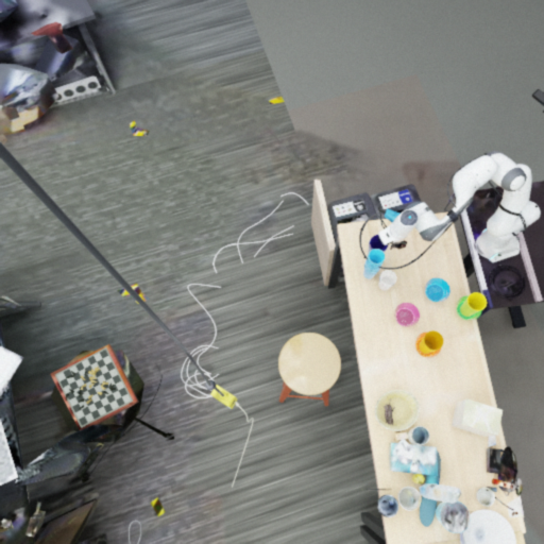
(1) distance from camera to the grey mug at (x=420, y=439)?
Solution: The camera is 2.46 m from the grey mug at (x=420, y=439).
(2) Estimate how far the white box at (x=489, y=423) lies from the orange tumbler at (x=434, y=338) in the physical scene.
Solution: That's roughly 0.43 m.
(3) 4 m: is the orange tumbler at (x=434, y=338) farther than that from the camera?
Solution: no
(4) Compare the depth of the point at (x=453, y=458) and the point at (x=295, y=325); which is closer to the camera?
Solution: That would be the point at (x=453, y=458).
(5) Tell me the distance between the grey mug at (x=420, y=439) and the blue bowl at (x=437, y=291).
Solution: roughly 0.71 m
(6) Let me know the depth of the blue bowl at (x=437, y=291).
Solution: 2.68 m or so.
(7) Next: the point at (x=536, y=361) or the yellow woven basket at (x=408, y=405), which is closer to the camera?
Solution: The nearer one is the yellow woven basket at (x=408, y=405).
